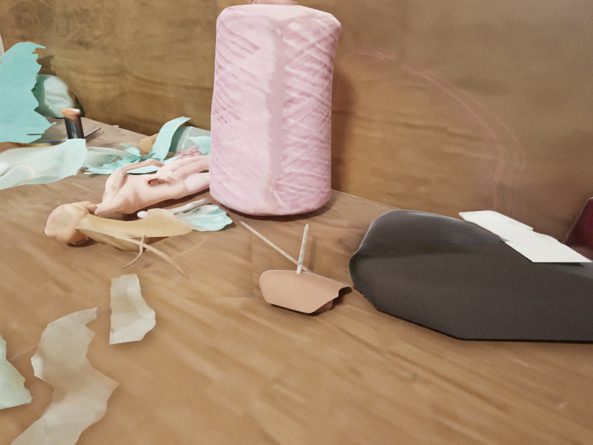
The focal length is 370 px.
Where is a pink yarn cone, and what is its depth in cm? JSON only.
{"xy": [279, 94], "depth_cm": 29.9}
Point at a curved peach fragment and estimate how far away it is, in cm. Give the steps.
Position in the image: (318, 294)
Edges: (259, 280), (333, 299)
Size in the image = √((333 - 259)² + (299 - 280)²) = 76 px
Real size ≈ 4.9 cm
Depth = focal length · real size / size in the image = 370 · 4.9 / 76 = 23.9 cm
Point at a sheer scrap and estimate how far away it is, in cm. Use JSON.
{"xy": [70, 371], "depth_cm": 18.4}
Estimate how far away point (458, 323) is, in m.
0.22
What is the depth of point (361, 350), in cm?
21.2
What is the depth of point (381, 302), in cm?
23.6
